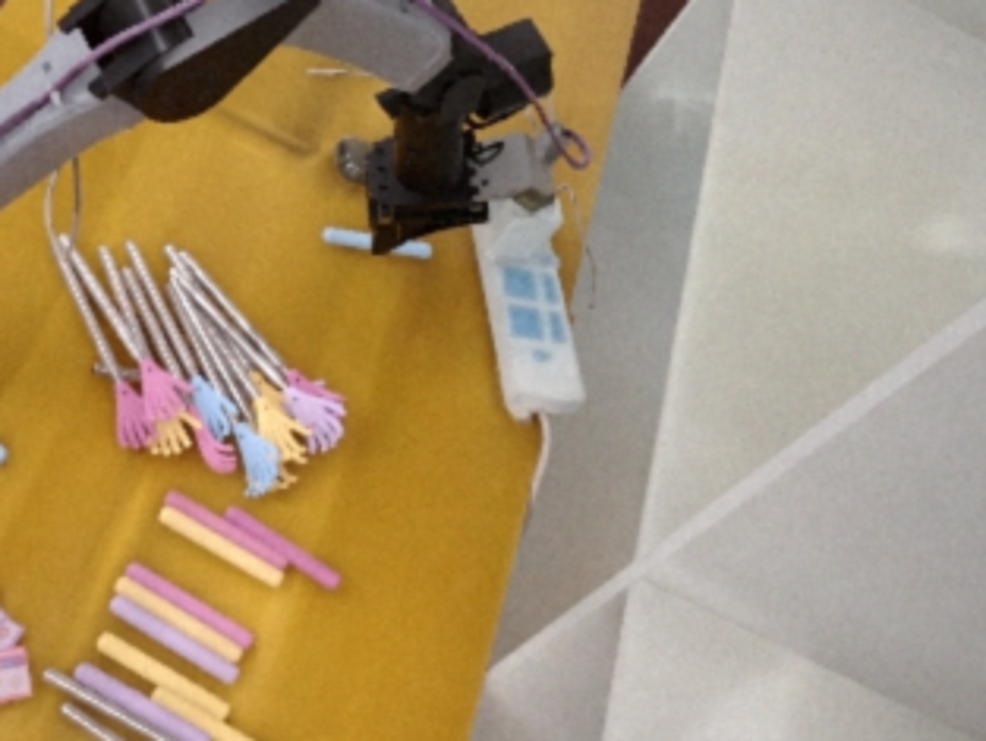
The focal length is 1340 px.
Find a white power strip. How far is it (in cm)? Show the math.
Position in the image: (527, 367)
Opposite edges: (491, 325), (566, 310)
Apparent size = √((566 − 491)² + (325 − 310)²) = 76 px
Real size ≈ 7.3 cm
Depth = focal length × real size / apparent size = 1340 × 7.3 / 76 = 128.7 cm
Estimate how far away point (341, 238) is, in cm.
120.8
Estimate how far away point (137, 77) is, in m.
0.795
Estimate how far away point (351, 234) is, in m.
1.212
